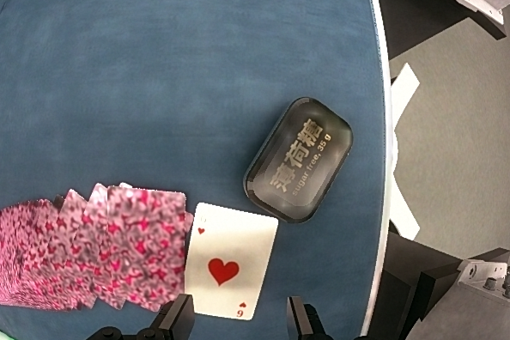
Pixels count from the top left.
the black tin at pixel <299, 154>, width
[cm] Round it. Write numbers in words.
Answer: Five centimetres.
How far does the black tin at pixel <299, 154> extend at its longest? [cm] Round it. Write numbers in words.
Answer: Seven centimetres.
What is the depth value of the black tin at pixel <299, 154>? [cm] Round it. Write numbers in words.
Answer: Fourteen centimetres.
